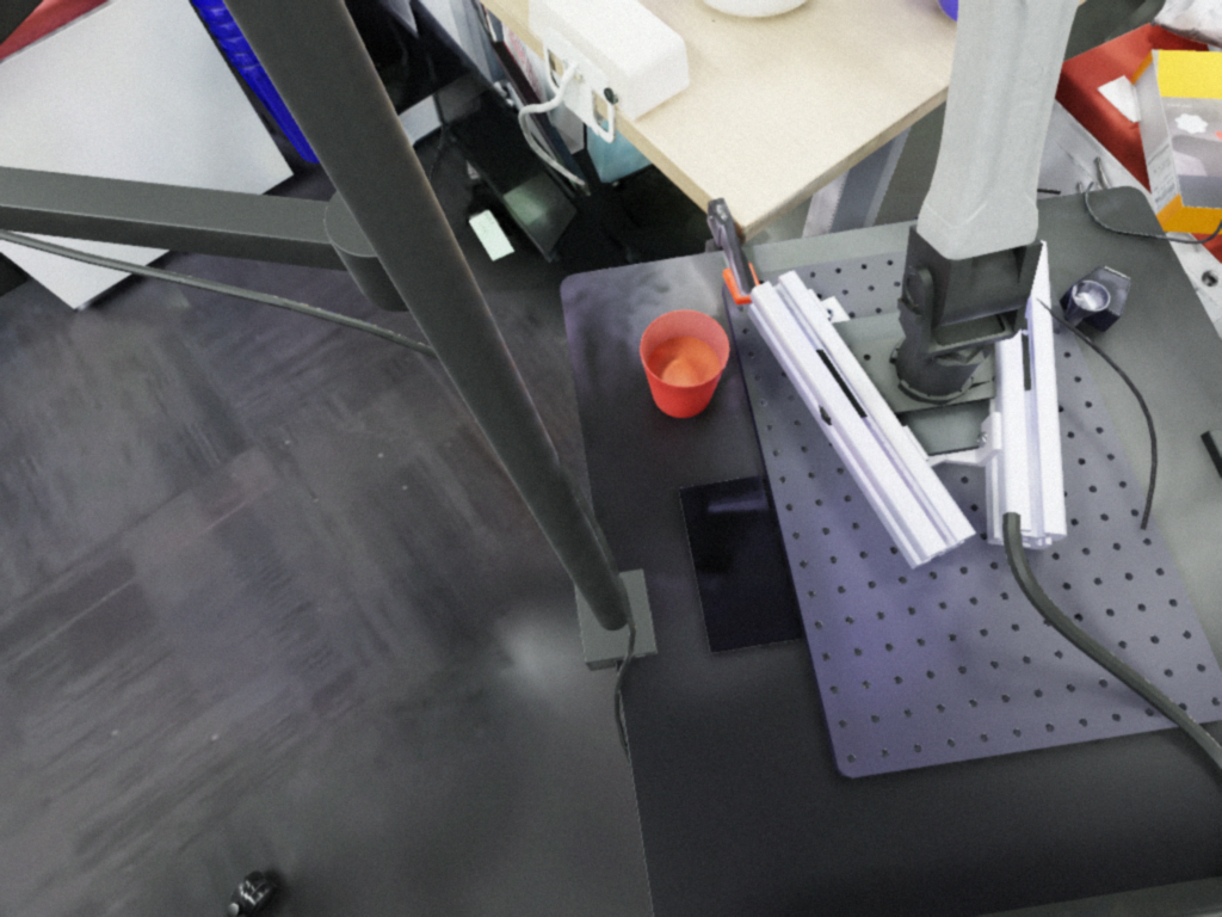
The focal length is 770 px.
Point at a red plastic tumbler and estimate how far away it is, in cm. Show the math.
Location: (698, 355)
Opposite edges: (658, 407), (700, 312)
Size in pixels = √((700 − 658)² + (407 − 312)²) = 104 px
Physical size ≈ 9.3 cm
Distance from the camera = focal length × physical size ÷ size in pixels = 770 × 9.3 ÷ 104 = 68.9 cm
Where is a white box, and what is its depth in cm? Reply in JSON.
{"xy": [633, 38], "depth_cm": 78.1}
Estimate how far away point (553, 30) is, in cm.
81.8
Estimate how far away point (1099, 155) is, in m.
1.060
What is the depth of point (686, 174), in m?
0.783
